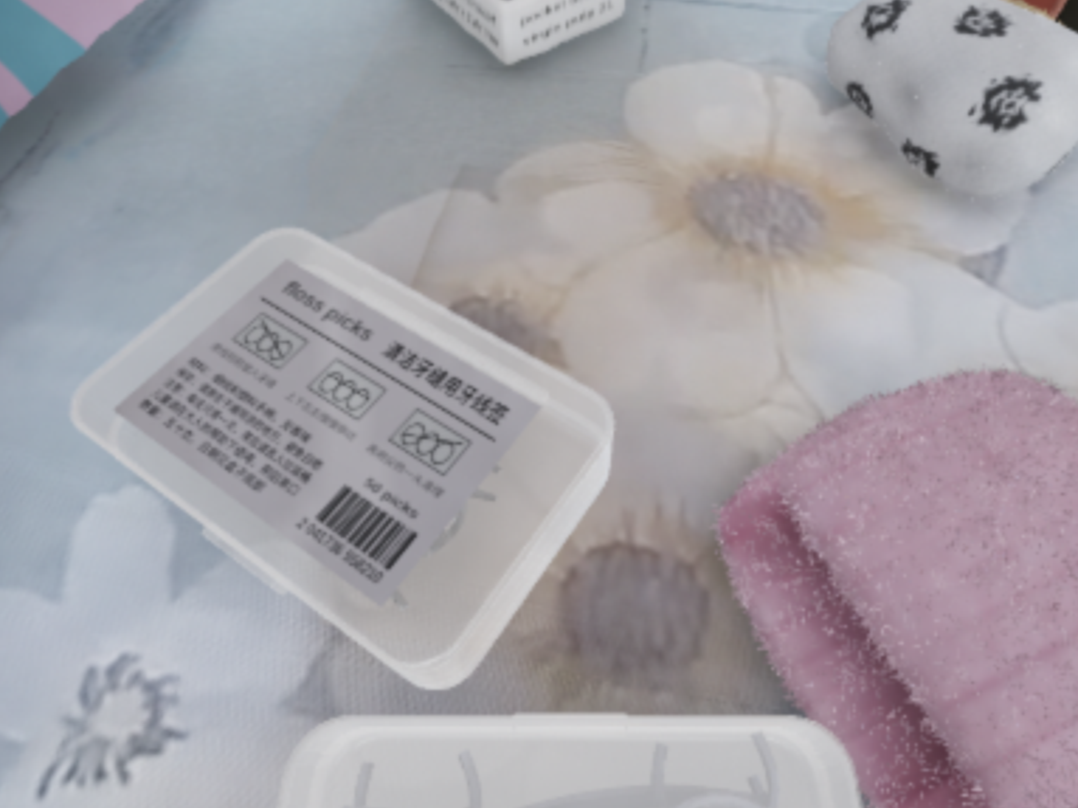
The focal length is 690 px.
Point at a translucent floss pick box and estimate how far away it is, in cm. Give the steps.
Pixel: (325, 373)
Endpoints: (249, 570), (432, 301)
Size in pixels = sqrt((432 - 249)^2 + (570 - 301)^2) = 325 px
Actual size ≈ 5.9 cm
Depth = focal length * actual size / size in pixels = 690 * 5.9 / 325 = 12.5 cm
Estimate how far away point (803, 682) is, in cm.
11.4
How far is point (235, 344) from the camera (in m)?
0.13
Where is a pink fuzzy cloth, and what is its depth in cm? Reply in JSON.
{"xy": [938, 623], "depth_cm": 10.0}
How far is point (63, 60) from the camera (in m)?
0.19
